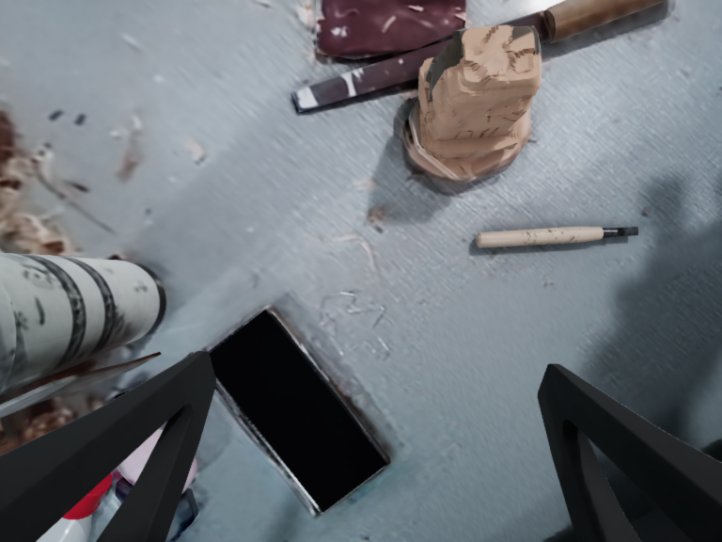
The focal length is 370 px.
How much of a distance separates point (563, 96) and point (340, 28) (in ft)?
0.627

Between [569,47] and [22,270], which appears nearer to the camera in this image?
[22,270]

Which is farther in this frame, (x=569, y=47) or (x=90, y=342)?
(x=569, y=47)

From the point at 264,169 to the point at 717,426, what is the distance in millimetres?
435

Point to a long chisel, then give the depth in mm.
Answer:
[384, 71], 297 mm

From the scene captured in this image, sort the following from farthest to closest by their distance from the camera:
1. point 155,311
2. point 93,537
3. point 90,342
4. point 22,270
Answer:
point 93,537 > point 155,311 > point 90,342 > point 22,270

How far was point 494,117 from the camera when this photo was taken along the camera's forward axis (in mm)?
236

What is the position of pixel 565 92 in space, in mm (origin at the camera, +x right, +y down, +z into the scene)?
(168, -146, 302)

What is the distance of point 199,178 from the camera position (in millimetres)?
311

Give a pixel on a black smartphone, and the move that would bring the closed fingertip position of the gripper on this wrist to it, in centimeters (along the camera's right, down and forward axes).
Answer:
(289, 410), offset (-6.3, 8.5, 19.3)

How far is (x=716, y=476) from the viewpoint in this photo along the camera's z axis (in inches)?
2.38

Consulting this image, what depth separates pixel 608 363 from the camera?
30.7cm

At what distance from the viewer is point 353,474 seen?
30.4cm

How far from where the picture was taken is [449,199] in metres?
0.306

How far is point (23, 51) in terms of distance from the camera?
1.024 feet

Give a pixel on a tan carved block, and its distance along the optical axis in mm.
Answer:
(480, 76), 208 mm

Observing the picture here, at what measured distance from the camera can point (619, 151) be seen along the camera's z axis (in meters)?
0.302

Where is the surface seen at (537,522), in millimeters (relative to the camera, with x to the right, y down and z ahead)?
(150, 213, 312)

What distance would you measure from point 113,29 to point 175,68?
62mm

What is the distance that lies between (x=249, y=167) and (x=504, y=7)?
0.810 feet
